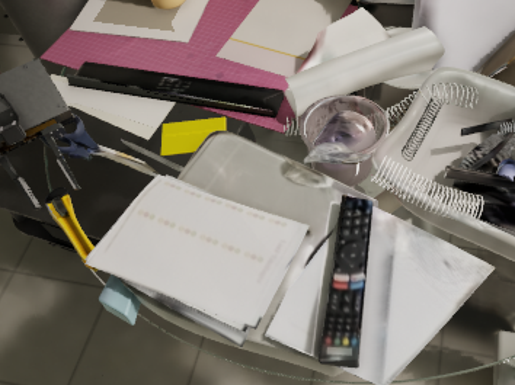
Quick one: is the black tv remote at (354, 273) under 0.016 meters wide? no
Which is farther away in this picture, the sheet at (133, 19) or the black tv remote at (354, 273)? the sheet
